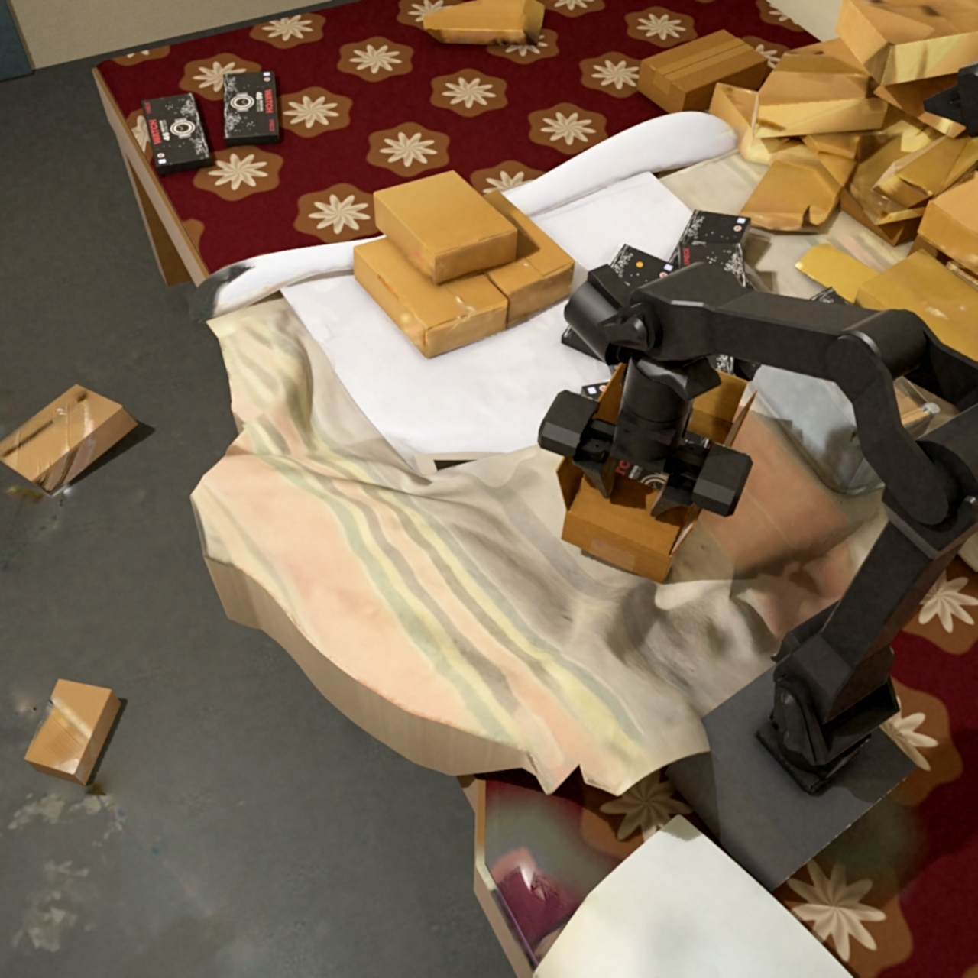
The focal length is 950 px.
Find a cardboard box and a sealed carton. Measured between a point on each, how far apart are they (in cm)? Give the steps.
Cardboard box: pixel (791, 202), depth ≈ 140.7 cm
Sealed carton: pixel (542, 276), depth ≈ 125.3 cm
Offset across the image ≈ 40.3 cm
Depth offset = 140.7 - 125.3 = 15.4 cm
Total distance = √(offset across the image² + depth offset²) = √(40.3² + 15.4²) = 43.1 cm
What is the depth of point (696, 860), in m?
0.861
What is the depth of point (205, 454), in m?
1.747
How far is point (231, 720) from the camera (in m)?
1.454
